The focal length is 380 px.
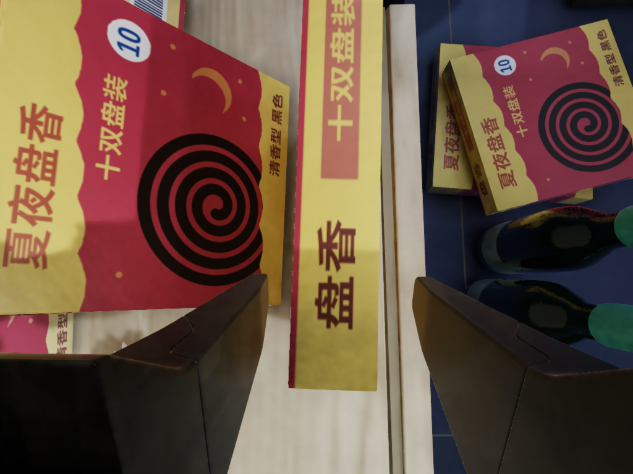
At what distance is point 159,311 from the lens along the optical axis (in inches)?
9.19

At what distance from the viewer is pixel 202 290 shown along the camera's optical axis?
0.18 meters

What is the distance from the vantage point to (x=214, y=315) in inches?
3.07

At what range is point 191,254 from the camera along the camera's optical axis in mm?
178

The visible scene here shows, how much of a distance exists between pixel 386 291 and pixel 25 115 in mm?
193

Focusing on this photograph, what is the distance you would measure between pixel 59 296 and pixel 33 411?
0.391 feet

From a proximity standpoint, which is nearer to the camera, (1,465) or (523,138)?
(1,465)

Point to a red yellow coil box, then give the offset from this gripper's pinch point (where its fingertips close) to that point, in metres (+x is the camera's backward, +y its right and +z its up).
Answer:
[333, 155], offset (0.010, -0.003, 0.038)

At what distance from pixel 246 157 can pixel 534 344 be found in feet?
0.55

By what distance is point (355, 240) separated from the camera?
100mm

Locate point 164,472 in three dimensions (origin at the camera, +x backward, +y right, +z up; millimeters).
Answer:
(-52, -21, -32)

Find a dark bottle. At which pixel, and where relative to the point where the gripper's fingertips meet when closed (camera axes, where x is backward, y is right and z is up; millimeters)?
(553, 249), offset (-118, 137, 9)

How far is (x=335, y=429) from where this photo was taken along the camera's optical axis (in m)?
0.22

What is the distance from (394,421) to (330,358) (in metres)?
0.16

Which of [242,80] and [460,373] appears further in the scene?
[242,80]

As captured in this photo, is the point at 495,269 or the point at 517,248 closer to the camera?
the point at 517,248

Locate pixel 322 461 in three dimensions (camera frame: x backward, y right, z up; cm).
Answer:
(-22.2, 0.3, -13.1)

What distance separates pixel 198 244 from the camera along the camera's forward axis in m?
0.18

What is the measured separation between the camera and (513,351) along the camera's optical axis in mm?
65
